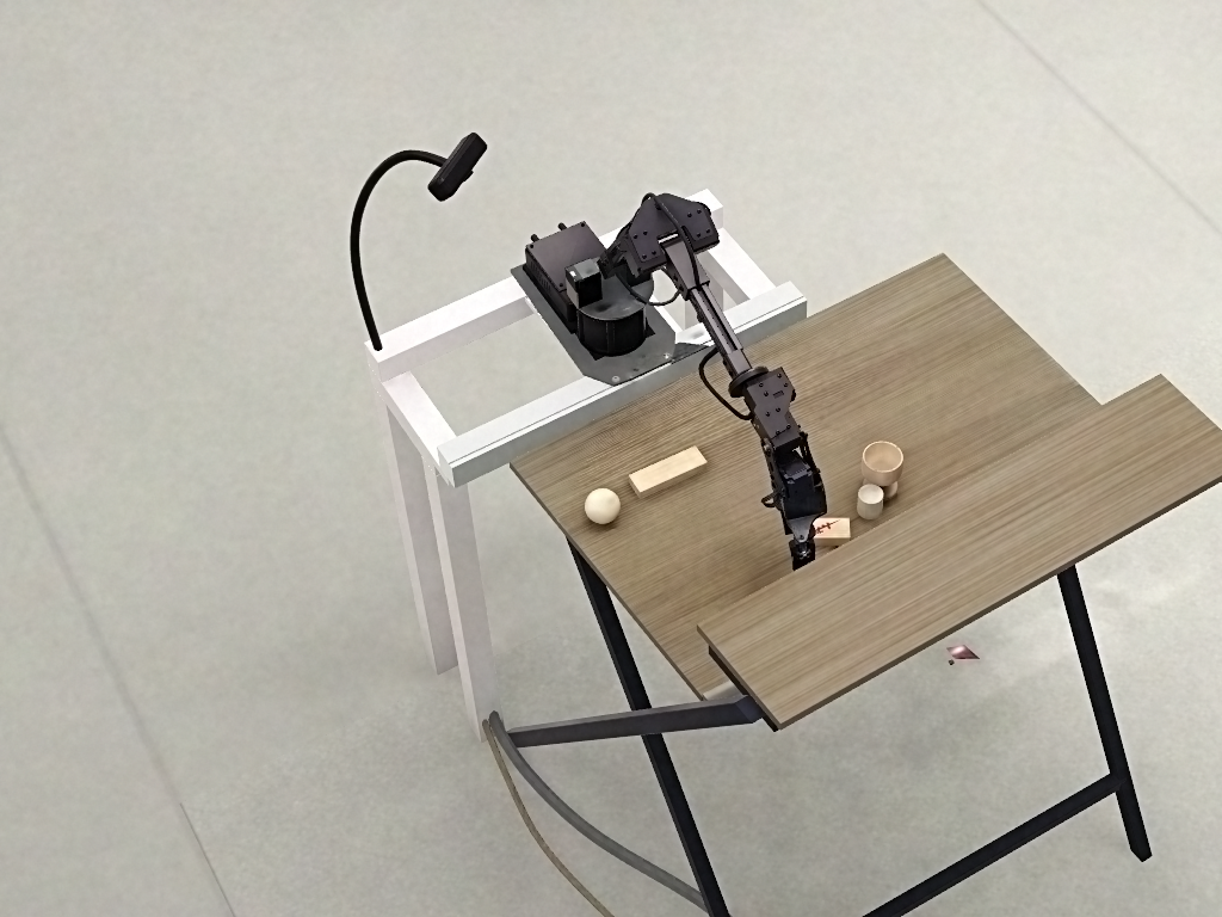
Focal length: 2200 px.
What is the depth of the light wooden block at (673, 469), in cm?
265.7
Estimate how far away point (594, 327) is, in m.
2.700
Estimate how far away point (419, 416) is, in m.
2.743
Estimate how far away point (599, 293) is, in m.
2.674
